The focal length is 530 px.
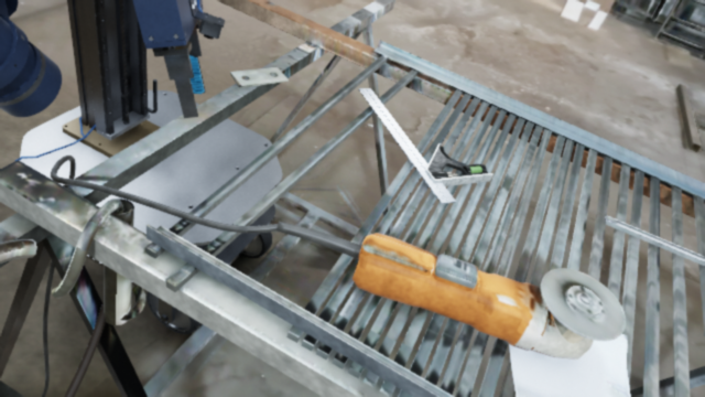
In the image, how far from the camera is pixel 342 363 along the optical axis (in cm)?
54.0

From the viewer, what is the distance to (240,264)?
1.72 meters

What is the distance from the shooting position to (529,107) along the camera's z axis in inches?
40.59

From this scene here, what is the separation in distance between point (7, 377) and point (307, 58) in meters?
1.06

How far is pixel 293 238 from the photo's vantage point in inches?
66.98

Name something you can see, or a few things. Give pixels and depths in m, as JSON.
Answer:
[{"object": "combination square", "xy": [441, 179], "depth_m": 0.790}, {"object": "grey steel rail", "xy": [557, 127], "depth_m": 1.025}, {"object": "orange angle grinder", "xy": [431, 278], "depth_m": 0.578}]

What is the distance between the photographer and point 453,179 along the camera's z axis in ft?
2.62

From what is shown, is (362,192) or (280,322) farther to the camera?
(362,192)

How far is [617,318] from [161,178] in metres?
1.11

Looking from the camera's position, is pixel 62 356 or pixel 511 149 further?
pixel 62 356

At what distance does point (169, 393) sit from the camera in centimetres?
136.3

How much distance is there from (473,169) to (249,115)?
166.5 centimetres

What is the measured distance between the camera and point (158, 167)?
137.7 cm

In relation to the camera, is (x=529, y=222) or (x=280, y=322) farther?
(x=529, y=222)

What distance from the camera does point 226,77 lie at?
99.08 inches

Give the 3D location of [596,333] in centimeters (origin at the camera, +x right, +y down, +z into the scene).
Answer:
(24.7, 13.7, 54.1)

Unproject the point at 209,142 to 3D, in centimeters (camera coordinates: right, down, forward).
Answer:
(-40.0, -15.6, 149.6)

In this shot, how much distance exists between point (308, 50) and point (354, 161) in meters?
1.15
